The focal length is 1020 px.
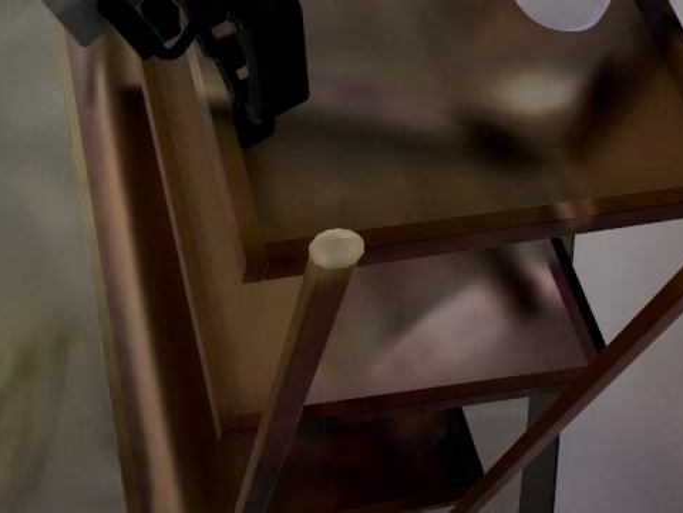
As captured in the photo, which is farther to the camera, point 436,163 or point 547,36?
point 547,36

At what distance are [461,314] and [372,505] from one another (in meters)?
0.283

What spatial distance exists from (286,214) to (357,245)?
0.081m

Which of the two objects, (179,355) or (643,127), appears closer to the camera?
(643,127)

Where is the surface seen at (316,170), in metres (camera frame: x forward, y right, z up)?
(0.534, -0.013, 0.045)

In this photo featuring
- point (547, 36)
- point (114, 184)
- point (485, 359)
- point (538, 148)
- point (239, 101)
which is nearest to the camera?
point (239, 101)

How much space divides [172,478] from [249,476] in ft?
0.902

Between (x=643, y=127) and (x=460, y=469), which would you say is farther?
(x=460, y=469)

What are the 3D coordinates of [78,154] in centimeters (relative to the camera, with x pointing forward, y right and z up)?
(107.2, -27.7, 10.7)

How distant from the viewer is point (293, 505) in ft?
3.108

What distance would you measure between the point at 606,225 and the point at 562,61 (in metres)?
0.119

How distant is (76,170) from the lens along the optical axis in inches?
41.80

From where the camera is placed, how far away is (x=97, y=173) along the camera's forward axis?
1.084 meters

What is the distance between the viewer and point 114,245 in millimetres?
1044

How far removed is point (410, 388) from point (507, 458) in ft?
0.493

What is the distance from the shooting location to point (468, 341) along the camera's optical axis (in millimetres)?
756

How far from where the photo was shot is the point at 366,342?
2.415 ft

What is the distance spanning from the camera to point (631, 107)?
61.1 centimetres

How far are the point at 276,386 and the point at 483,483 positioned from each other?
377 millimetres

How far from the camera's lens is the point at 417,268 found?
77.9cm

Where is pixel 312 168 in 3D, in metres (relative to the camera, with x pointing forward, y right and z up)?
(0.534, -0.015, 0.046)

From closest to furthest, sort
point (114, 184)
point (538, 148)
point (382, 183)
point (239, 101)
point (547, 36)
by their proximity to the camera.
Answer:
point (239, 101), point (382, 183), point (538, 148), point (547, 36), point (114, 184)

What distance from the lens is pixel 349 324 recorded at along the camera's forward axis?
0.741 m
